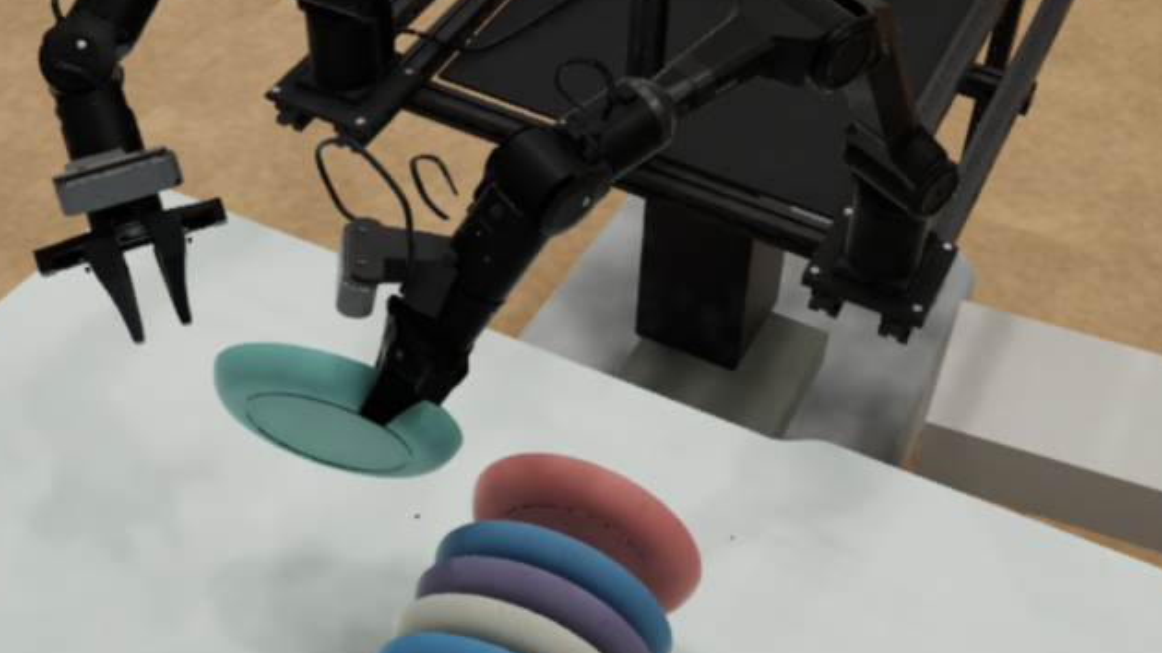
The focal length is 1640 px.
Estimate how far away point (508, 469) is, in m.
1.29
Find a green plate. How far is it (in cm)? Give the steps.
Position in the image: (294, 406)
Opposite edges: (214, 371), (457, 452)
Span in the image = sqrt((457 - 214)^2 + (452 - 371)^2) = 256 px
True span: about 19.2 cm
Depth = focal length * true span / span in the image = 1640 * 19.2 / 256 = 123.0 cm
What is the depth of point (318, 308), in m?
1.66
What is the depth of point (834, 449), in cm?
156.3
